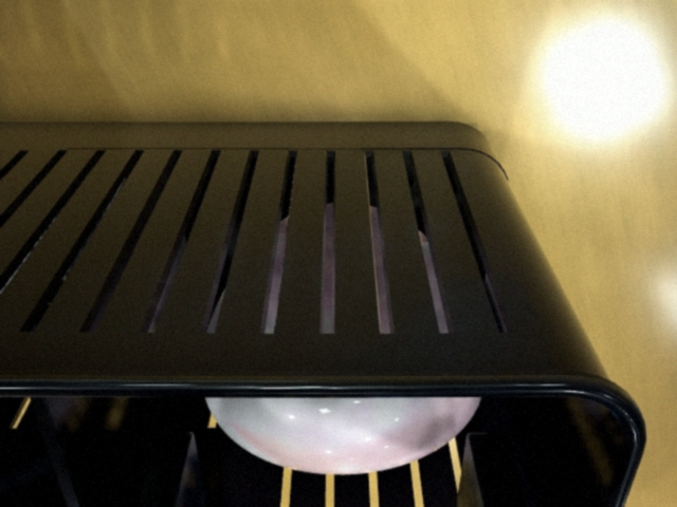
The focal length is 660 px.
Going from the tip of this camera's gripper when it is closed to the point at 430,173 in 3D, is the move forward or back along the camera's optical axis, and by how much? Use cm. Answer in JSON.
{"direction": "forward", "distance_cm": 3.5}

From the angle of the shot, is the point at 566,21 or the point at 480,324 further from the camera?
the point at 566,21

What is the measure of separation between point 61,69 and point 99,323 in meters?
0.10

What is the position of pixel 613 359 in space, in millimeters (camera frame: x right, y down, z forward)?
(101, 39, 245)

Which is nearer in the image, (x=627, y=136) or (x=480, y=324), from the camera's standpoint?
(x=480, y=324)

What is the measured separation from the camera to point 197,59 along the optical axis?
18.3 centimetres

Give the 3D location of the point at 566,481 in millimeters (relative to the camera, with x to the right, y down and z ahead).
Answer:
(46, 46, 133)

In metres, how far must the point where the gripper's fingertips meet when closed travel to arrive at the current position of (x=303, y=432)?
0.006

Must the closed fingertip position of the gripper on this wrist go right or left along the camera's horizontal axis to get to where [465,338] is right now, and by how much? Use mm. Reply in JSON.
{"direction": "right", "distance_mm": 23}

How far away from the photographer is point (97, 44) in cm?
18.0

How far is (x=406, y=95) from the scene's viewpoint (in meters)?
0.19

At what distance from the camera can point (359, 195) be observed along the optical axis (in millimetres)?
152

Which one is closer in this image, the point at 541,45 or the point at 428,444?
the point at 428,444

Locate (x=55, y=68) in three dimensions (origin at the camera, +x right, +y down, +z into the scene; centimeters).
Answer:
(-7.8, -5.1, 18.4)

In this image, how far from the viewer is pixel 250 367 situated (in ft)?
0.34

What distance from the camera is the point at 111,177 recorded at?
0.523 ft

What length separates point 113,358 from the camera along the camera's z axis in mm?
105

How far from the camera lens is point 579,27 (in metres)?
0.18

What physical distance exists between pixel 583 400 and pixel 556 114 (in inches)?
3.84

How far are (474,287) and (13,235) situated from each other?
0.09 metres

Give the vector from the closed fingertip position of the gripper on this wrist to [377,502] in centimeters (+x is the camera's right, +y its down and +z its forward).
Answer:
(1.9, 7.2, 16.6)

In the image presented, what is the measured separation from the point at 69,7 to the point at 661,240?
0.19 m

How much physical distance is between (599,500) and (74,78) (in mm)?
166

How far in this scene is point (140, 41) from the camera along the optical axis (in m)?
0.18

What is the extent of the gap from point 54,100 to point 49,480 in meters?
0.10

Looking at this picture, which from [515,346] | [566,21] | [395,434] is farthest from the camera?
[566,21]

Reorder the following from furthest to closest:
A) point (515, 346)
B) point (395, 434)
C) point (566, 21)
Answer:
point (566, 21)
point (395, 434)
point (515, 346)
